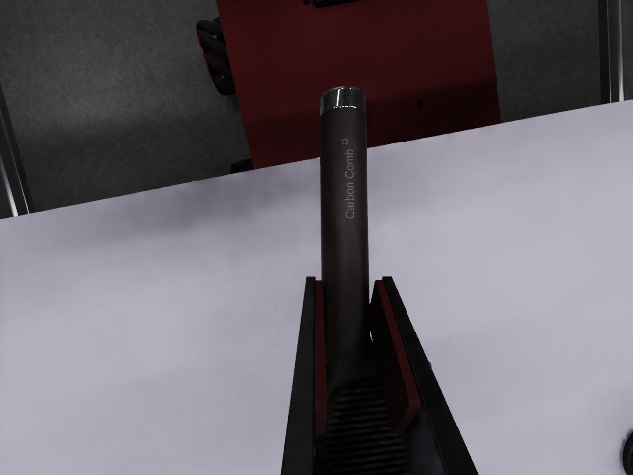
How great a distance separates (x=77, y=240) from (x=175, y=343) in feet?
0.386

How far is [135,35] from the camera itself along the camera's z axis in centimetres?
75.7

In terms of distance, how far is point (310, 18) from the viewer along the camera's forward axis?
0.468m

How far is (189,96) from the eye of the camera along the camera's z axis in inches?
30.76

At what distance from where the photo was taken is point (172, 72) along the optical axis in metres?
0.772

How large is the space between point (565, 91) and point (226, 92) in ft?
3.864

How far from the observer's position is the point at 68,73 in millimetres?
755

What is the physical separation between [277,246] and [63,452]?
10.50 inches

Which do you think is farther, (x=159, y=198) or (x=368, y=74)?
(x=368, y=74)

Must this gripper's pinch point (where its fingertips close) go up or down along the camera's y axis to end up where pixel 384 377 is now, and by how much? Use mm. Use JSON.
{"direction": "down", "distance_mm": 21}

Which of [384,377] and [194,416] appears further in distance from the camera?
[194,416]

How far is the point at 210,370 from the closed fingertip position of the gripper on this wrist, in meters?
0.186

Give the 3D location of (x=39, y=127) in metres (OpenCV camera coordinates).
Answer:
(-0.897, -0.357, 0.764)

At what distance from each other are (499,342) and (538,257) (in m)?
0.089

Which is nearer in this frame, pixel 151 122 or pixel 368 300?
pixel 368 300

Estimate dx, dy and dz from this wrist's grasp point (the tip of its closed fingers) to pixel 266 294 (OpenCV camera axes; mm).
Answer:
(-57, 25, 114)

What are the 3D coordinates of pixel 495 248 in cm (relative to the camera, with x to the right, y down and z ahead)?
(16.6, 1.1, 21.9)

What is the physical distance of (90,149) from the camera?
778mm

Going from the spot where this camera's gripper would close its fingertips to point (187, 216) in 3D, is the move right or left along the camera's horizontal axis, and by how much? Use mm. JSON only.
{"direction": "left", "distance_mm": 121}

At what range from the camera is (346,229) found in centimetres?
8.7

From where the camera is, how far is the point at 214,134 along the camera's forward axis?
796mm

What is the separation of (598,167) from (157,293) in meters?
0.411

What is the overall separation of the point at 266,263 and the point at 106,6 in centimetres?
111.3

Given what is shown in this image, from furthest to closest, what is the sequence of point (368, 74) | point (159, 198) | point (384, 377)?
point (368, 74) → point (159, 198) → point (384, 377)

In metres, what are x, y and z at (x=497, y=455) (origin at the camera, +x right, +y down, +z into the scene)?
(0.181, 0.219, 0.237)

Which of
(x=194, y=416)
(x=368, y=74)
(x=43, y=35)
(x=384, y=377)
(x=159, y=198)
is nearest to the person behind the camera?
(x=384, y=377)

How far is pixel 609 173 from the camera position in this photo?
0.713 ft
